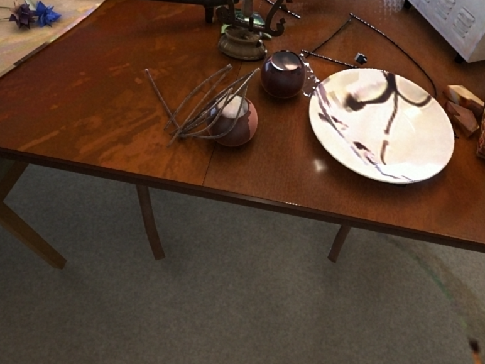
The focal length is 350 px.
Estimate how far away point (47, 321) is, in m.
1.032
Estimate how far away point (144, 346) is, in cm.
102.8
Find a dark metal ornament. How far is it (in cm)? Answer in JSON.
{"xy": [250, 49], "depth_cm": 58.2}
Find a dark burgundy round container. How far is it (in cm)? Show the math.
Position in the image: (286, 78)
Edges: (283, 50), (283, 98)
Size in pixels = 98 - 50 = 48 px
Actual size ~ 7.3 cm
Depth = focal length * actual size / size in pixels = 350 * 7.3 / 48 = 53.2 cm
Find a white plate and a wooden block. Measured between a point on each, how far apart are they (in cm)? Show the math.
White plate: at (378, 119), depth ~ 55.1 cm
Wooden block: at (467, 99), depth ~ 58.3 cm
Offset in the image plane ~ 16.4 cm
Depth offset = 58.3 - 55.1 = 3.2 cm
Total distance = sqrt(offset in the image plane**2 + depth offset**2) = sqrt(16.4**2 + 3.2**2) = 16.7 cm
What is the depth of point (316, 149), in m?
0.511
